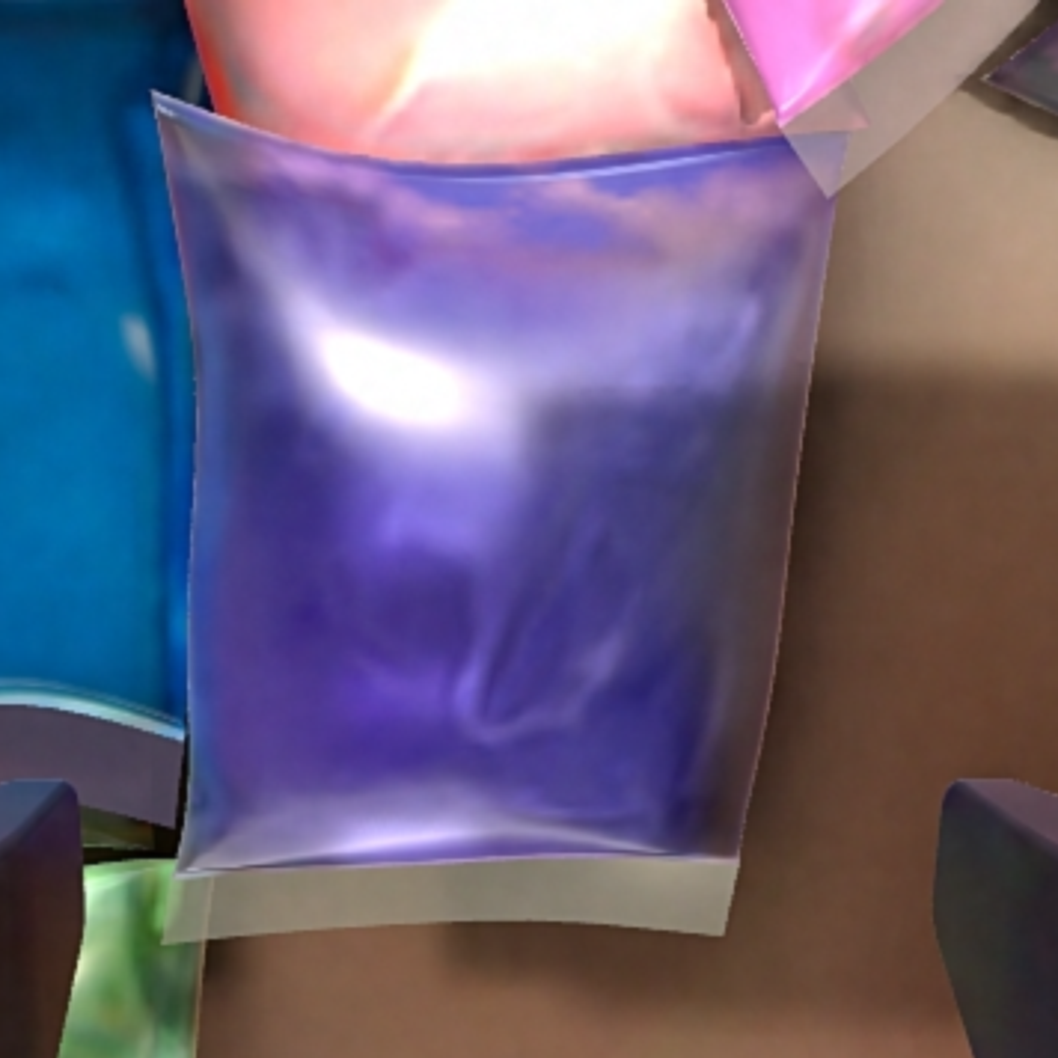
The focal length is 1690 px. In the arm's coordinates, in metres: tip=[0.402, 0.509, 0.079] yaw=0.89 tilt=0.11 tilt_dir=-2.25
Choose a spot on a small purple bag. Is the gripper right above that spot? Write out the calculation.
Small purple bag: pixel (625, 375)
Going straight down, the gripper lands at: (538, 665)
Offset right in the picture ≈ 0.007 m
Offset up in the picture ≈ 0.025 m
Picture right, in the arm's axes = (cos(yaw), sin(yaw)) = (cos(0.89), sin(0.89)) = (0.629, 0.777)
Picture up, in the arm's axes = (-sin(yaw), cos(yaw)) = (-0.777, 0.629)
Move = offset right * picture right + offset up * picture up = 0.007 * (0.629, 0.777) + 0.025 * (-0.777, 0.629) = (-0.015, 0.021) m
New position = tip + move = (0.402, 0.509) + (-0.015, 0.021) = (0.387, 0.530) m
Length of the move = sqrt((-0.015)^2 + 0.021^2) = 0.026 m
Lined up (within 0.02 m)? 0.026 >= 0.02, so no
